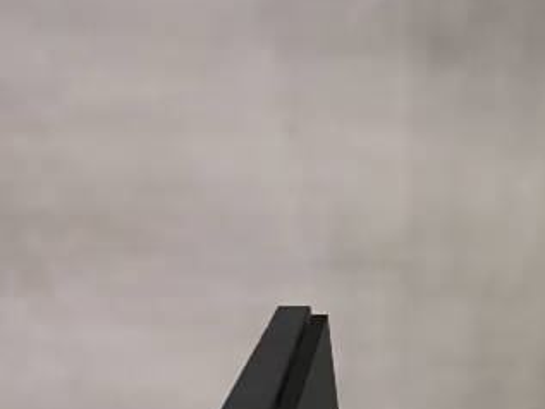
Q: i need the depth for the spot at pixel x=210, y=52
A: From the lens, the spot at pixel x=210, y=52 is about 22.0 cm away.
Q: In this picture, how far from the camera is the spot at pixel x=214, y=253?
A: The z-distance from the camera to the spot at pixel x=214, y=253 is 24.6 cm.
Q: Find the distance between the spot at pixel x=496, y=146 and the camera.
A: From where the picture was taken, the spot at pixel x=496, y=146 is about 21.5 cm away.
Q: Where along the depth axis is the spot at pixel x=231, y=35, counting from the camera?
A: The spot at pixel x=231, y=35 appears at a camera distance of 21.7 cm.
Q: Has the spot at pixel x=521, y=141 got more than 40 cm of space between it and the camera?
A: No.
